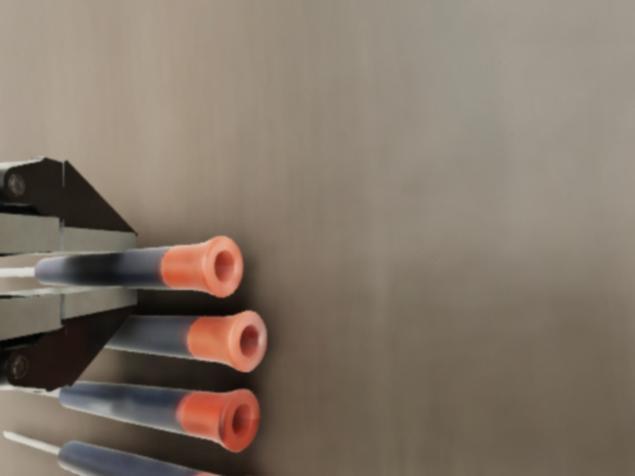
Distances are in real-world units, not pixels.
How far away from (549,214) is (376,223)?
41 mm

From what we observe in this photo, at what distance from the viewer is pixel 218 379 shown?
0.505ft

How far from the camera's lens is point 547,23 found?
0.371 ft

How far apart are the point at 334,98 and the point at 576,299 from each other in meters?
0.077

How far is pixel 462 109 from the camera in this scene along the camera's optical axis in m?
0.121

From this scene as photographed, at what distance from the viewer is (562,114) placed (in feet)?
0.365

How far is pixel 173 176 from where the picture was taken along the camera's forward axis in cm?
16.4

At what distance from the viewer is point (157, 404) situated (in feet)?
0.487

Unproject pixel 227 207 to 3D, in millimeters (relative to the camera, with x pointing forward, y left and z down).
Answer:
(153, 27, -9)

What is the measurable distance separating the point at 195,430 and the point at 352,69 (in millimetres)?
107

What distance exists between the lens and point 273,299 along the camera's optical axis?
14.5 centimetres

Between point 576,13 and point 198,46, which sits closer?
point 576,13

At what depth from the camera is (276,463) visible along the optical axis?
0.144 meters

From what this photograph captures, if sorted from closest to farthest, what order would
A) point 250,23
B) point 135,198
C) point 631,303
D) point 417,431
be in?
point 631,303 → point 417,431 → point 250,23 → point 135,198

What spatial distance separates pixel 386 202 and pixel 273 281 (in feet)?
0.132

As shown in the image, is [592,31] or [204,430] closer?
[592,31]

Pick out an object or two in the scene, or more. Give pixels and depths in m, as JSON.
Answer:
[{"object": "red capped screwdriver", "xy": [137, 272], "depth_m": 0.143}]

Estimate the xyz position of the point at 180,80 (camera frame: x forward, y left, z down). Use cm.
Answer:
(16.3, 4.4, -5.1)
